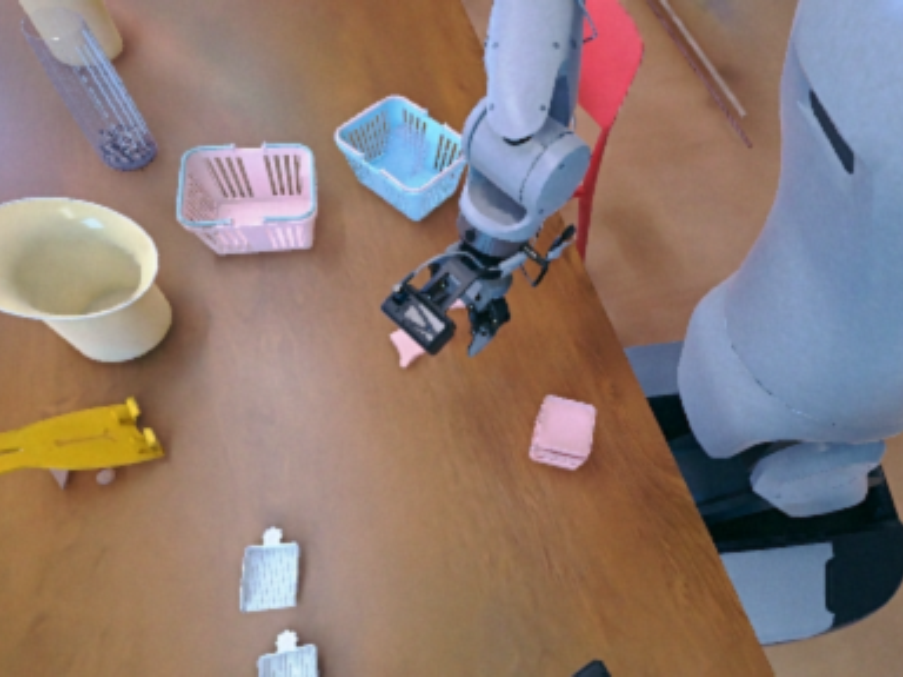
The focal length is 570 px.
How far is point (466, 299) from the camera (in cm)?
61.2
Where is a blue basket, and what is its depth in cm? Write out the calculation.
Location: (415, 191)
Edge pixels: (355, 117), (454, 190)
Span in the image = √((454 − 355)² + (190 − 117)²) = 123 px
Real span ≈ 16.9 cm
Depth = focal length × real span / span in the image = 570 × 16.9 / 123 = 78.3 cm
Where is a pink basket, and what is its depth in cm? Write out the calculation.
Location: (273, 224)
Edge pixels: (246, 148), (246, 251)
Span in the image = 251 − 148 = 103 px
Real span ≈ 13.4 cm
Depth = focal length × real span / span in the image = 570 × 13.4 / 103 = 74.2 cm
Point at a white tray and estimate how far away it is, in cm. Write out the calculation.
Location: (269, 574)
Edge pixels: (269, 529), (269, 608)
Span in the image = 608 − 529 = 79 px
Real span ≈ 7.6 cm
Depth = focal length × real span / span in the image = 570 × 7.6 / 79 = 54.8 cm
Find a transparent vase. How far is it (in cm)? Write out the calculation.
Location: (64, 50)
Edge pixels: (65, 103), (115, 73)
Span in the image = √((115 − 65)² + (103 − 73)²) = 58 px
Real span ≈ 7.0 cm
Depth = focal length × real span / span in the image = 570 × 7.0 / 58 = 68.8 cm
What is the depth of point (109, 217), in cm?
61.7
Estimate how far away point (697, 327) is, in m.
0.638
